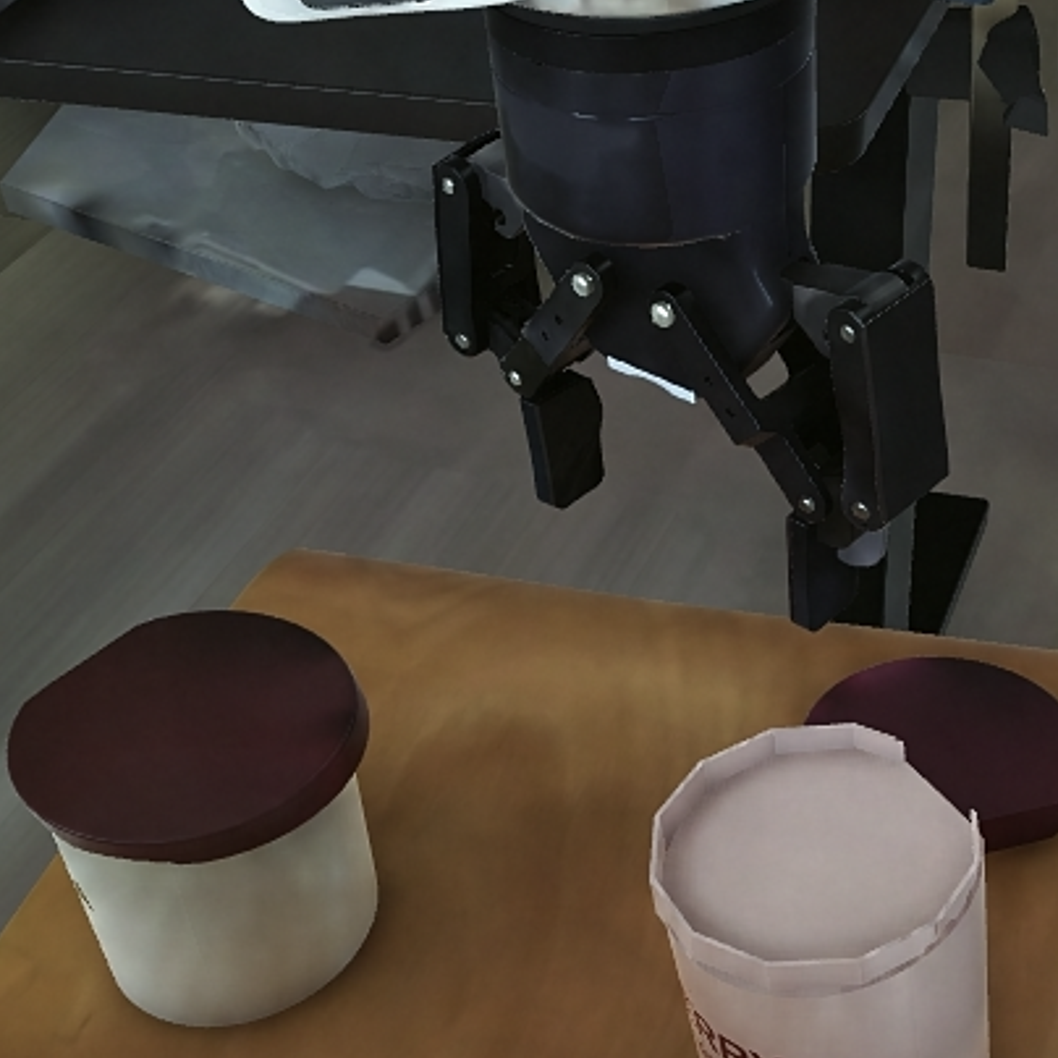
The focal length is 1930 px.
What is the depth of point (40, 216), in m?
2.286
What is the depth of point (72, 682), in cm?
57.3
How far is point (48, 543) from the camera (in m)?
1.814
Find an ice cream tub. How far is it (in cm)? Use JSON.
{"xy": [213, 920], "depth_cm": 56.1}
